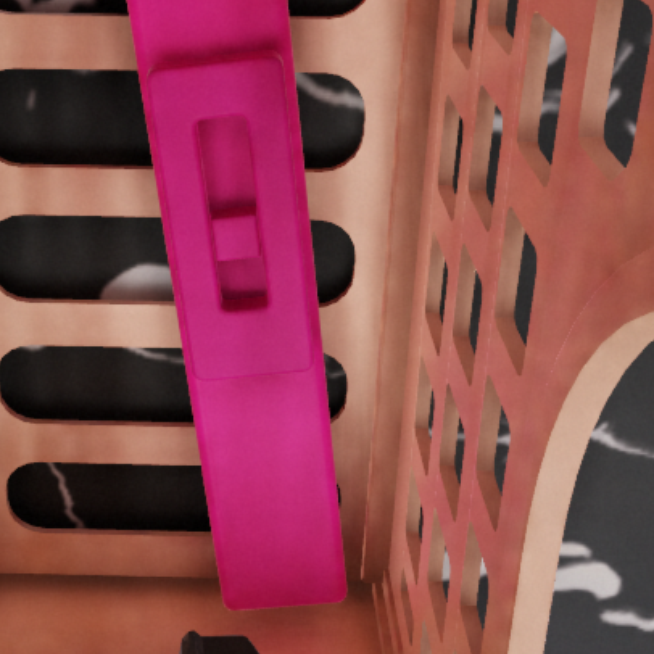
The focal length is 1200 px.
[INFO] point x=95, y=331 depth (from camera): 199 mm
[INFO] point x=95, y=331 → point x=471, y=84 length: 81 mm
[INFO] depth at point x=630, y=538: 232 mm
[INFO] farther of point x=282, y=641 and point x=471, y=84: point x=282, y=641
[INFO] depth of point x=311, y=614: 223 mm
